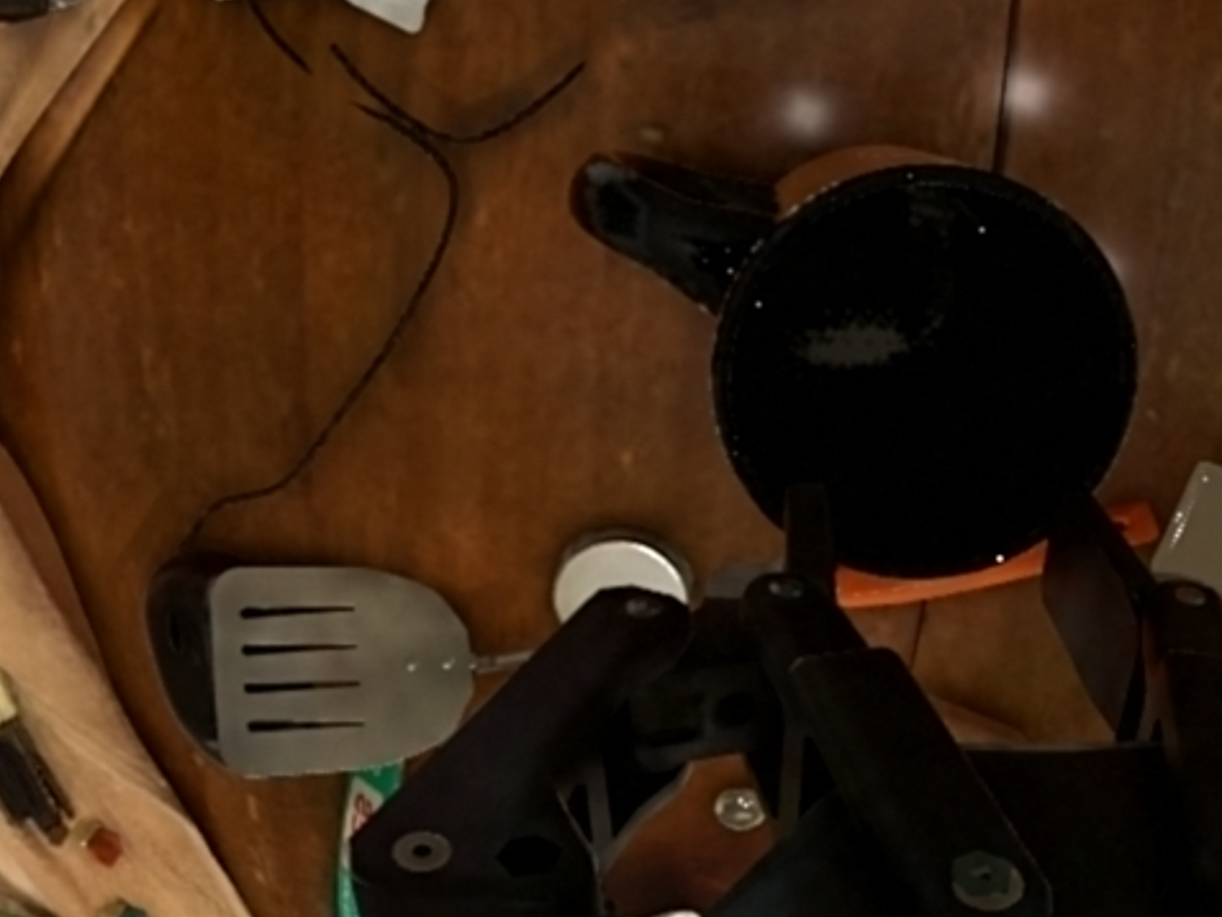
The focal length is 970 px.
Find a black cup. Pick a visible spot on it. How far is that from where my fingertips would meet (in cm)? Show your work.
Where the fingertips would meet: pixel (937, 532), depth ≈ 17.1 cm
Black cup: pixel (910, 283), depth ≈ 25.7 cm
Ahead = object depth - fingertip depth = 25.7 - 17.1 = 8.6 cm
Right of the fingertips ≈ 1.3 cm
Down from the fingertips ≈ -6.8 cm
Total distance = √(ahead² + right² + down²) = √(8.6² + 1.3² + (-6.8)²) = 11.0 cm
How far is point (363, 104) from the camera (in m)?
0.246
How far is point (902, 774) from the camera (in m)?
0.085
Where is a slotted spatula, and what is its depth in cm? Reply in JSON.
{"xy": [406, 622], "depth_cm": 30.4}
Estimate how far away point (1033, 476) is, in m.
0.203
